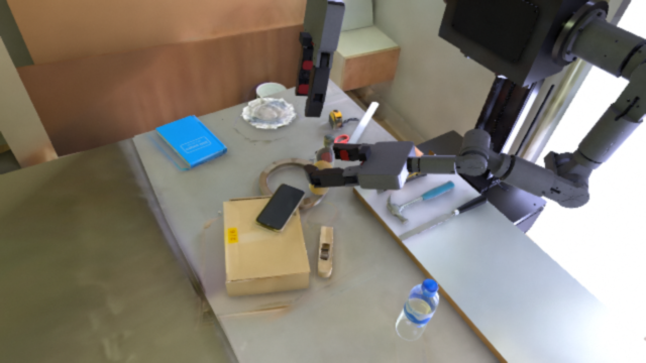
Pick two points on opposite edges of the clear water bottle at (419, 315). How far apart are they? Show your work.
Physical size ≈ 6.1 cm
Opposite edges: (403, 307), (429, 320)
Apparent size = √((429 - 403)² + (320 - 307)²) = 29 px
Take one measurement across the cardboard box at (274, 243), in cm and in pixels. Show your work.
Physical size ≈ 20.0 cm
Opposite edges: (225, 247), (304, 242)
Apparent size = √((304 - 225)² + (247 - 242)²) = 79 px
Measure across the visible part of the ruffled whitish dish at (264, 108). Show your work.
Physical size ≈ 19.3 cm
Opposite edges: (243, 110), (295, 115)
Apparent size = √((295 - 243)² + (115 - 110)²) = 52 px
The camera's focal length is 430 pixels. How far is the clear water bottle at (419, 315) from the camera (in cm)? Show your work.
Depth = focal length × physical size / apparent size = 430 × 6.1 / 29 = 90.4 cm
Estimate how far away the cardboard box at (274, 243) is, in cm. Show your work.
Depth = focal length × physical size / apparent size = 430 × 20.0 / 79 = 108.9 cm
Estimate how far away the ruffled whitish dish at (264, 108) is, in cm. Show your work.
Depth = focal length × physical size / apparent size = 430 × 19.3 / 52 = 159.6 cm
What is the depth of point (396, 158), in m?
1.119
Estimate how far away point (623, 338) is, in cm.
103.5
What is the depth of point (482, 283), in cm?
111.2
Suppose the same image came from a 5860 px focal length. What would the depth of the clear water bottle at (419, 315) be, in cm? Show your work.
Depth = focal length × physical size / apparent size = 5860 × 6.1 / 29 = 1232.6 cm
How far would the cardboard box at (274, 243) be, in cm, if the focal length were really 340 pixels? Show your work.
Depth = focal length × physical size / apparent size = 340 × 20.0 / 79 = 86.1 cm
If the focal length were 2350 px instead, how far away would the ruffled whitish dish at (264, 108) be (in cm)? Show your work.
Depth = focal length × physical size / apparent size = 2350 × 19.3 / 52 = 872.2 cm
